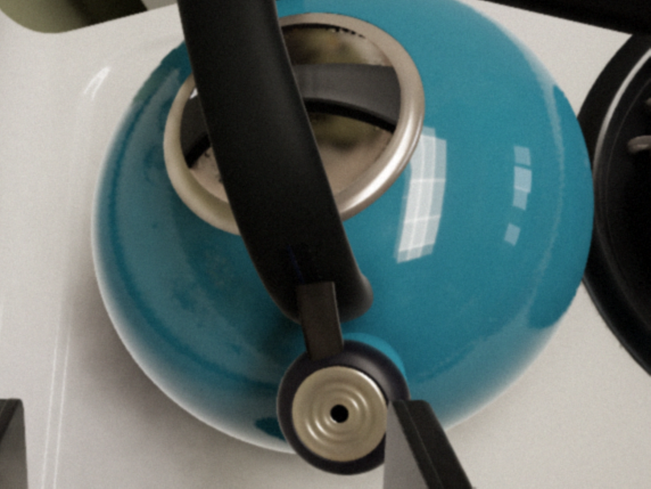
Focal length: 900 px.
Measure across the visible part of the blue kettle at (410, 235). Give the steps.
Physical span ~ 18.2 cm
Opposite edges: (91, 235), (591, 235)
Span in pixels = 591 - 91 = 500 px
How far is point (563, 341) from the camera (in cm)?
37.5
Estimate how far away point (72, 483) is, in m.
0.427
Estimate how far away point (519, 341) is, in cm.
30.6
